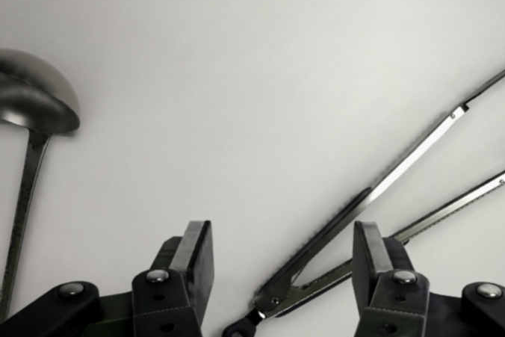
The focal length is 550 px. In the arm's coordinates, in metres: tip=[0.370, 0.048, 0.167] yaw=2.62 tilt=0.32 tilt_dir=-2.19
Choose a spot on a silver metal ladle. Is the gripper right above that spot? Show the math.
Silver metal ladle: pixel (39, 99)
Spot straight below the gripper: (273, 212)
Gap right in the picture ≈ -0.185 m
Gap up in the picture ≈ 0.089 m
Picture right, in the arm's axes = (cos(yaw), sin(yaw)) = (cos(2.62), sin(2.62)) = (-0.867, 0.498)
Picture up, in the arm's axes = (-sin(yaw), cos(yaw)) = (-0.498, -0.867)
Move = gap right × picture right + gap up × picture up = -0.185 × (-0.867, 0.498) + 0.089 × (-0.498, -0.867) = (0.116, -0.169) m
New position = tip + move = (0.370, 0.048) + (0.116, -0.169) = (0.486, -0.121) m
Length of the move = √(0.116² + (-0.169)²) = 0.205 m
Lined up (within 0.02 m)? 0.205 ≥ 0.02, so no
